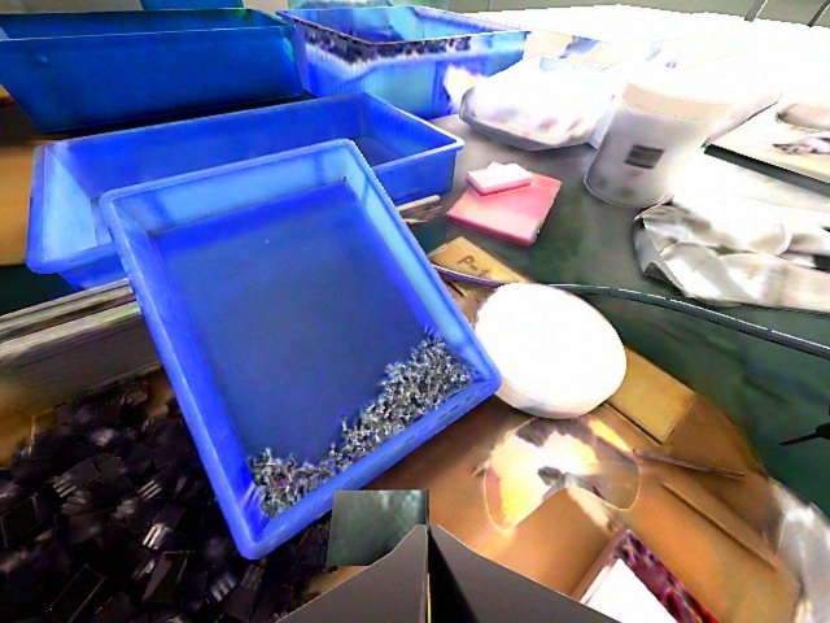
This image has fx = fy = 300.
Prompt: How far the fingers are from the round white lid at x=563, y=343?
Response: 0.169m

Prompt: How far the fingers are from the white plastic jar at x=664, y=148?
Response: 0.445m

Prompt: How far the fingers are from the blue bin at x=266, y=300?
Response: 0.173m

